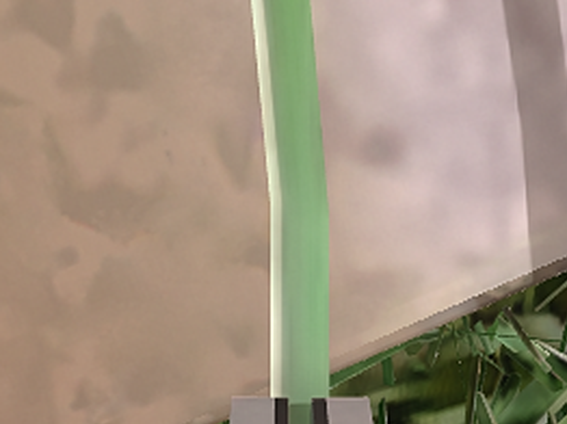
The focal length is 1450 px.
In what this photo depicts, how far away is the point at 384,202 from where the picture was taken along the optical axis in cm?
25.8

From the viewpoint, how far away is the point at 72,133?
25.2 cm

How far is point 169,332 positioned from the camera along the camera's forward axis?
0.26m

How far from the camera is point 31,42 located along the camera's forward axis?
24.8cm

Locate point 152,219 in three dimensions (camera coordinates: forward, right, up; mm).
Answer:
(255, -23, -1)

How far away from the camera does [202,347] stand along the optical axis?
0.853ft

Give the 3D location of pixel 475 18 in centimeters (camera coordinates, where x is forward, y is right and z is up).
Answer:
(25.4, 3.4, 3.4)

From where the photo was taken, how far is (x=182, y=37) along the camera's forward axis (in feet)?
0.82

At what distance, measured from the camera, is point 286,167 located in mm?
172

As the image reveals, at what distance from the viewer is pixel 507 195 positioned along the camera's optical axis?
260mm
